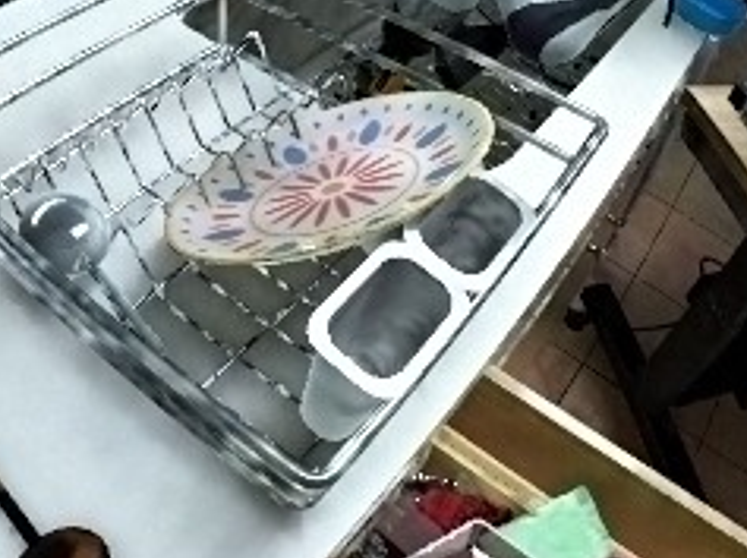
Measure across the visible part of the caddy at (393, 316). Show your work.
True span ~ 17.3 cm
Opposite edges: (299, 410), (516, 194)
Apparent span = sqrt((516 - 299)**2 + (410 - 194)**2) = 306 px
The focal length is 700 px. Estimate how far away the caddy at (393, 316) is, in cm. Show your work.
Depth = focal length * true span / apparent span = 700 * 17.3 / 306 = 39.6 cm
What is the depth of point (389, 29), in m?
0.839
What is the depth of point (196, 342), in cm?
46.0
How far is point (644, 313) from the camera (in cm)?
166.8
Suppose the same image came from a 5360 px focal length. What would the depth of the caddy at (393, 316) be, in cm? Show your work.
Depth = focal length * true span / apparent span = 5360 * 17.3 / 306 = 303.0 cm
